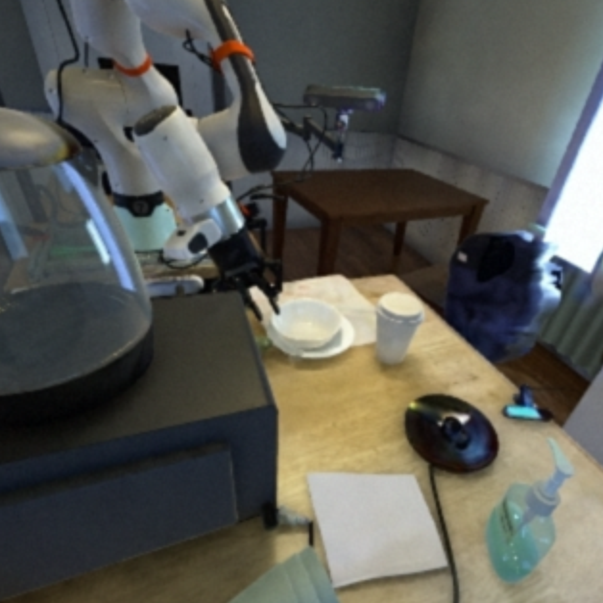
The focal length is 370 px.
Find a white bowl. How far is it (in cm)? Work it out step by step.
Position in the image: (298, 313)
Edges: (270, 322), (341, 322)
Apparent span = 341 - 270 = 71 px
Real span ~ 13.9 cm
Depth = focal length * real span / apparent span = 370 * 13.9 / 71 = 72.4 cm
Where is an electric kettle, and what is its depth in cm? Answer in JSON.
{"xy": [18, 250], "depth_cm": 22.0}
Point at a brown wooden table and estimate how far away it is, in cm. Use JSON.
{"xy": [431, 198], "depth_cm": 231.7}
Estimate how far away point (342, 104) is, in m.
0.783
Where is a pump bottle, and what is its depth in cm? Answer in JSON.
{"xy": [506, 527], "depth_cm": 40.2}
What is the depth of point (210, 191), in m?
0.528
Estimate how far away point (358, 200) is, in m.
2.108
